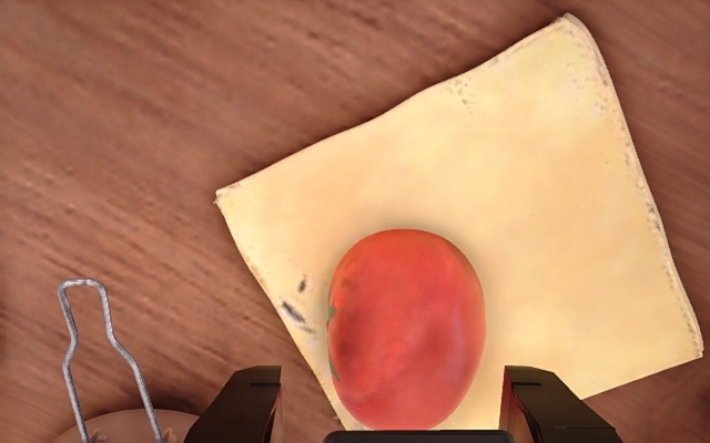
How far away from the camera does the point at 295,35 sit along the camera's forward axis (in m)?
0.19

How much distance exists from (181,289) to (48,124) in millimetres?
58

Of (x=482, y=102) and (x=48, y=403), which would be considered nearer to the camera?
(x=482, y=102)

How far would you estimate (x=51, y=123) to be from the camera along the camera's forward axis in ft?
0.65

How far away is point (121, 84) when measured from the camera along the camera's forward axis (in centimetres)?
19.4

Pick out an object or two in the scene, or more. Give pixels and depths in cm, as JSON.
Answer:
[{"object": "red tomato", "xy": [387, 335], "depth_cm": 18.1}, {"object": "silver metal pan", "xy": [156, 431], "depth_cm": 19.8}]

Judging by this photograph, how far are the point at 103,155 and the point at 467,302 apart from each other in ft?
0.35

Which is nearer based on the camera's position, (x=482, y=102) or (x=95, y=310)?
(x=482, y=102)

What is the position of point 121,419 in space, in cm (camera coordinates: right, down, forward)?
(-6.9, 5.9, 21.8)

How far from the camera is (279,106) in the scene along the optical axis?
0.642 ft

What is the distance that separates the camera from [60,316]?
216 millimetres

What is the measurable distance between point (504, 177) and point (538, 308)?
0.04 meters

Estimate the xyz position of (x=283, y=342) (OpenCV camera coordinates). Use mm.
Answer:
(-21, 36, 220)

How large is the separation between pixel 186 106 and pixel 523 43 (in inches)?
3.50

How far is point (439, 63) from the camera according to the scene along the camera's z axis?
0.630ft

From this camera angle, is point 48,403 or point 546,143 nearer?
point 546,143

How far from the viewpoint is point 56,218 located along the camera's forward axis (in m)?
0.21

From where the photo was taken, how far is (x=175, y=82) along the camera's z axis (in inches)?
7.61
